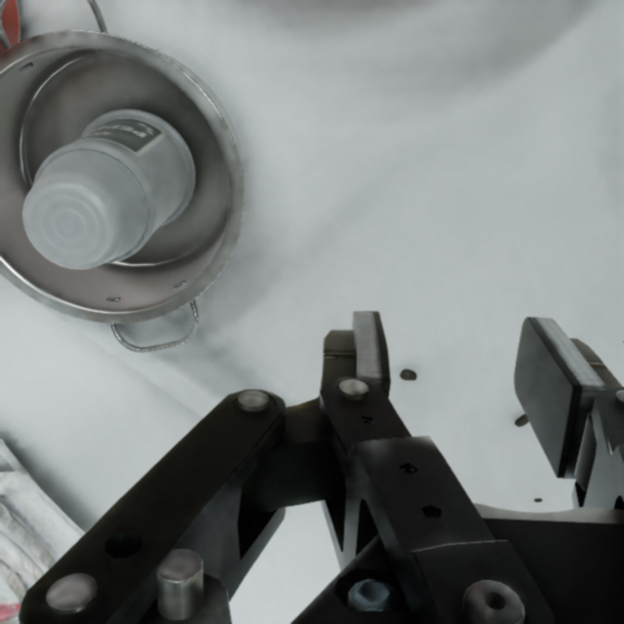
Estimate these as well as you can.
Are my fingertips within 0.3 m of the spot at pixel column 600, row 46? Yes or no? Yes
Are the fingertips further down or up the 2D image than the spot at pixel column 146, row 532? Up
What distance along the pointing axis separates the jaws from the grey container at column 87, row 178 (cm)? 3.6 cm
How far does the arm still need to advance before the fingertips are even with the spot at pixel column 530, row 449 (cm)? 10.6 cm
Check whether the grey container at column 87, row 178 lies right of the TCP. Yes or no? No
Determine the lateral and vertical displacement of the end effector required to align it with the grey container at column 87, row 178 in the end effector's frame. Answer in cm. 9.9 cm to the left and 3.5 cm up
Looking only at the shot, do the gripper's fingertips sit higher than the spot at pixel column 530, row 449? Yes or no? Yes
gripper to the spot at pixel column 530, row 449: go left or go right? Right
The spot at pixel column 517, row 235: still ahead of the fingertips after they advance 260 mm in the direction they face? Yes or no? No
